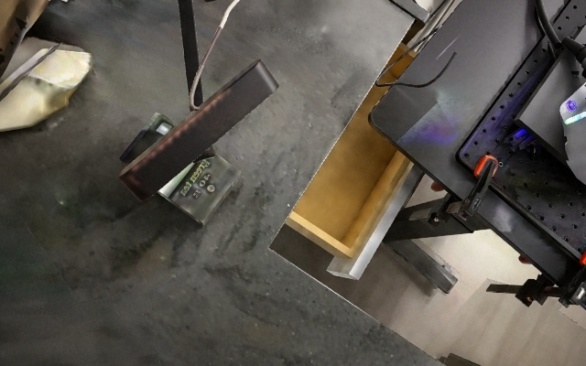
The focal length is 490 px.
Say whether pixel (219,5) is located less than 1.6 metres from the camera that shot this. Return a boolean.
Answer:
True
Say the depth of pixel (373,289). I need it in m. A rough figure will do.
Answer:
1.6
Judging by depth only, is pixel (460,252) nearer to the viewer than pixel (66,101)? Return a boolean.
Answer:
False
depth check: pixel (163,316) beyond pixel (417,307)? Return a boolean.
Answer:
False
